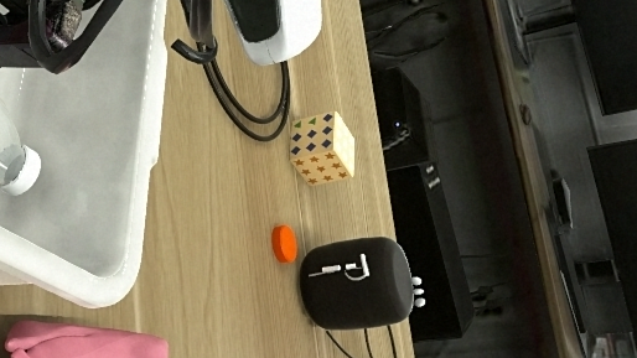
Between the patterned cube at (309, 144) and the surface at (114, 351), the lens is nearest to the surface at (114, 351).
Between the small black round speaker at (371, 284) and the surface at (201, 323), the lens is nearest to the surface at (201, 323).
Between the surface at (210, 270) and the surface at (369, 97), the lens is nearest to the surface at (210, 270).
